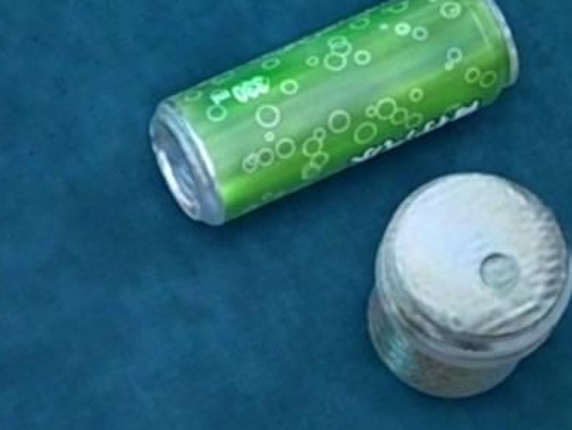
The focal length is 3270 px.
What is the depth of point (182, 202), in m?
1.364
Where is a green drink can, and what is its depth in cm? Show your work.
Location: (418, 83)
Edge pixels: (163, 174), (506, 22)
Apparent size = √((506 − 163)² + (174 − 22)²) = 375 px
Actual size ≈ 15.4 cm
Depth = focal length × actual size ÷ apparent size = 3270 × 15.4 ÷ 375 = 134.3 cm
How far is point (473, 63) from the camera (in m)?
1.343
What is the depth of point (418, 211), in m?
1.282
